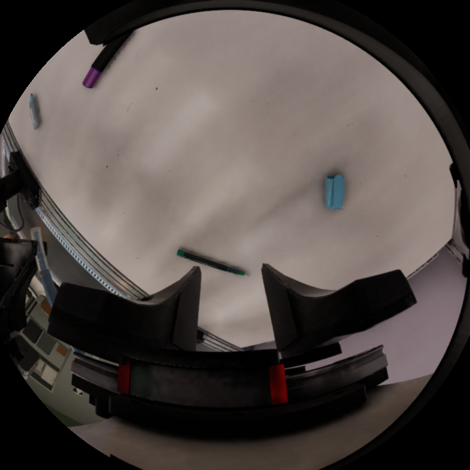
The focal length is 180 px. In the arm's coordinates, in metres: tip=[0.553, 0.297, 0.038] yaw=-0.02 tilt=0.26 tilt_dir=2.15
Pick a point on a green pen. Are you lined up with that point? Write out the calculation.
Green pen: at (186, 256)
Spot straight below the gripper: (239, 208)
Offset right in the image ≈ -0.085 m
Offset up in the image ≈ -0.078 m
Image right, in the arm's axes = (cos(yaw), sin(yaw)) = (cos(-0.02), sin(-0.02)) = (1.000, -0.020)
Image up, in the arm's axes = (-sin(yaw), cos(yaw)) = (0.020, 1.000)
Move = offset right · image right + offset up · image up = -0.085 · (1.000, -0.020) + (-0.078) · (0.020, 1.000) = (-0.087, -0.076) m
New position = tip + move = (0.553, 0.297) + (-0.087, -0.076) = (0.466, 0.221) m
Length of the move = √((-0.087)² + (-0.076)²) = 0.116 m
Lined up (within 0.02 m)? 0.116 ≥ 0.02, so no
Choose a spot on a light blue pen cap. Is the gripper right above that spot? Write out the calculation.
Light blue pen cap: at (331, 199)
Spot straight below the gripper: (239, 208)
Offset right in the image ≈ 0.115 m
Offset up in the image ≈ 0.024 m
Image right, in the arm's axes = (cos(yaw), sin(yaw)) = (cos(-0.02), sin(-0.02)) = (1.000, -0.020)
Image up, in the arm's axes = (-sin(yaw), cos(yaw)) = (0.020, 1.000)
Move = offset right · image right + offset up · image up = 0.115 · (1.000, -0.020) + 0.024 · (0.020, 1.000) = (0.115, 0.022) m
New position = tip + move = (0.553, 0.297) + (0.115, 0.022) = (0.668, 0.319) m
Length of the move = √(0.115² + 0.022²) = 0.117 m
Lined up (within 0.02 m)? 0.117 ≥ 0.02, so no
